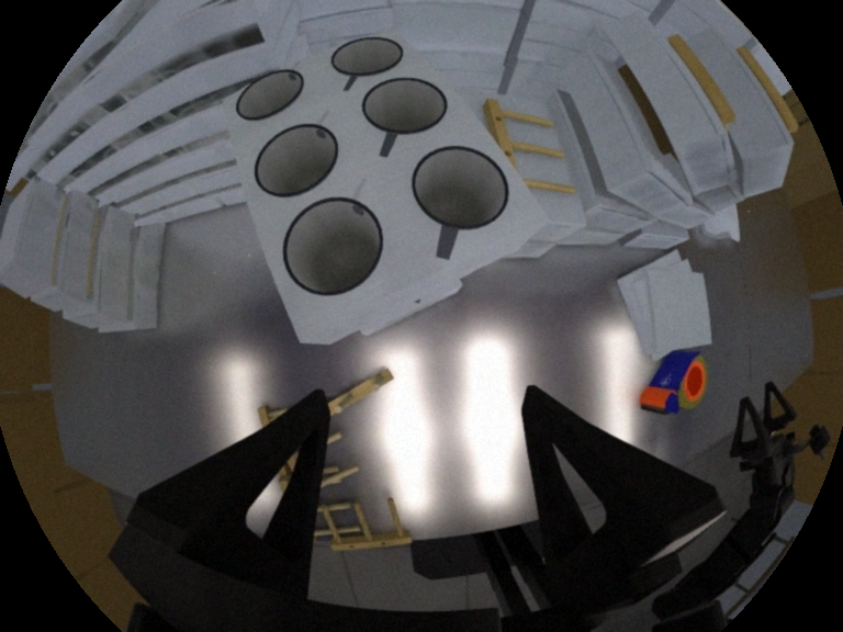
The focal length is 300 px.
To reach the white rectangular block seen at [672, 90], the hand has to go right.
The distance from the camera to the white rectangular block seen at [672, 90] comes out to 16.1 cm.
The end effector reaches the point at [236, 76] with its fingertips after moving 18.7 cm to the left, 19.5 cm up and 20.3 cm forward.
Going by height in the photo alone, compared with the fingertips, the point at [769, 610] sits lower.
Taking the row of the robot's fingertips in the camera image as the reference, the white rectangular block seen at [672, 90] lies above it.
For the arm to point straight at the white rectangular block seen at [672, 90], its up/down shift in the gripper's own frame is 19.7 cm up.
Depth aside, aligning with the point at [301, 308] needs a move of 6.1 cm to the left and 1.5 cm up.
